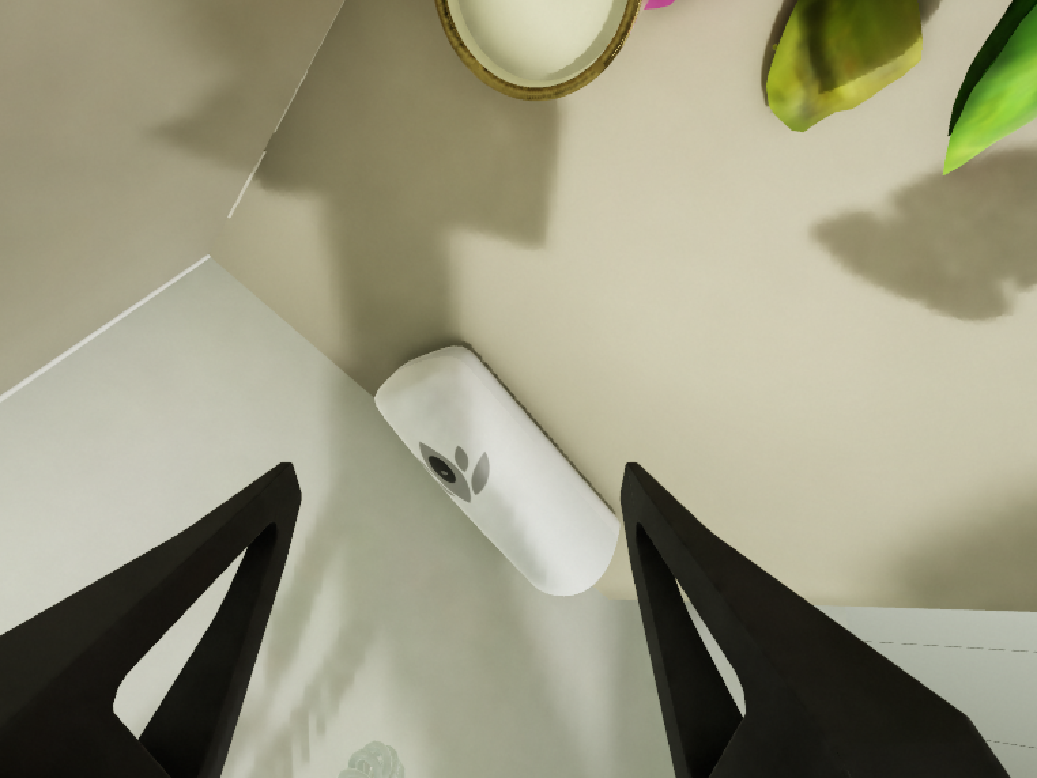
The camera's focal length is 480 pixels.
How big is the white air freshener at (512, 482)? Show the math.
Actual span ≈ 20.2 cm
Edge pixels: (407, 362), (597, 580)
Span in the image = √((597 - 407)² + (580 - 362)²) = 289 px
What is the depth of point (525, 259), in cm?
24.2
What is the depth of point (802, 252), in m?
0.190
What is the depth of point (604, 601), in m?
0.469
